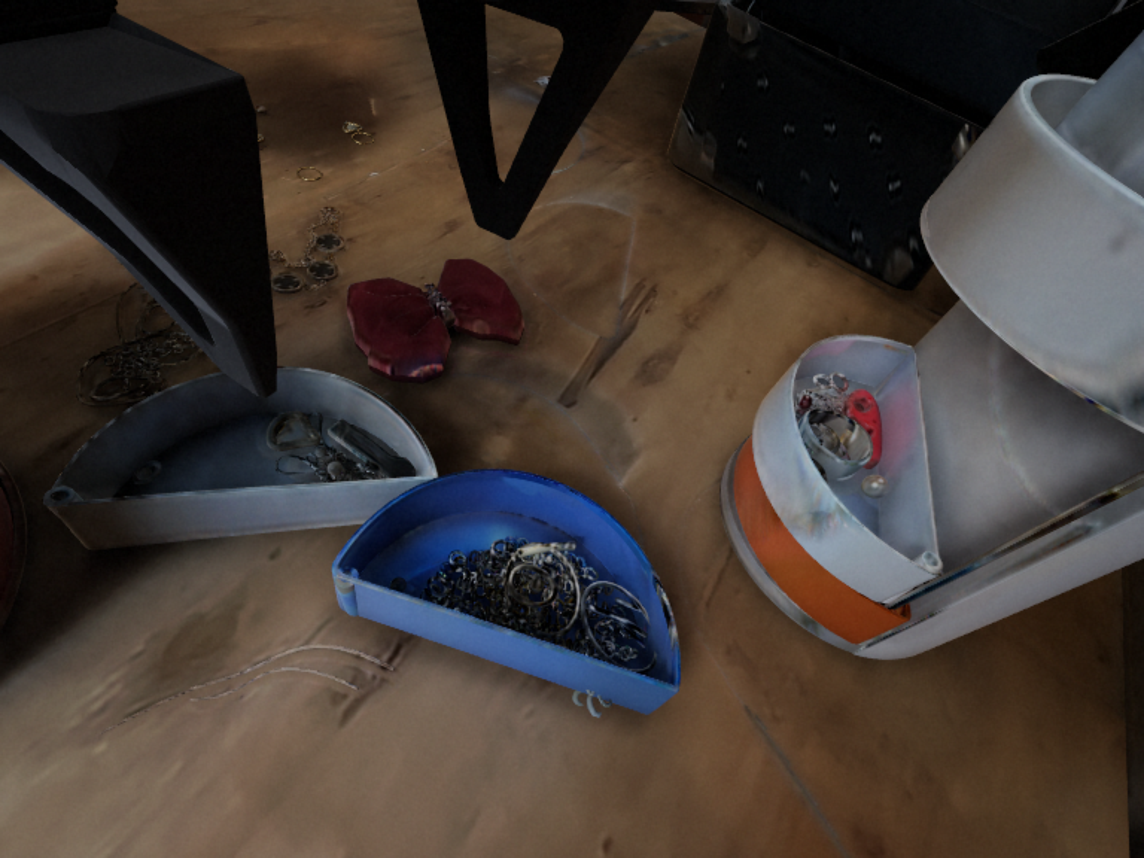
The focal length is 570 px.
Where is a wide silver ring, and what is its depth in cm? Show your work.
Position in the image: (840, 466)
Endpoints: (809, 409), (860, 468)
Size in the image = √((860 - 809)² + (468 - 409)²) = 78 px
Real size ≈ 2.6 cm
Depth = focal length · real size / size in the image = 570 · 2.6 / 78 = 19.0 cm
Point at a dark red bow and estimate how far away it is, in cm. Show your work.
Position in the image: (383, 318)
Endpoints: (354, 341), (516, 301)
Size in the image = √((516 - 354)² + (341 - 301)²) = 167 px
Real size ≈ 7.0 cm
Depth = focal length · real size / size in the image = 570 · 7.0 / 167 = 23.9 cm
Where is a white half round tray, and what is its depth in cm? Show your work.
Position in the image: (893, 562)
Endpoints: (761, 481), (929, 461)
Size in the image = √((929 - 761)² + (481 - 461)²) = 169 px
Real size ≈ 5.2 cm
Depth = focal length · real size / size in the image = 570 · 5.2 / 169 = 17.5 cm
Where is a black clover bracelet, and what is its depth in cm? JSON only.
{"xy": [319, 271], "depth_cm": 24.9}
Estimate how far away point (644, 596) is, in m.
0.178
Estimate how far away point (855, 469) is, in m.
0.192
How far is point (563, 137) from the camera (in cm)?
15.3
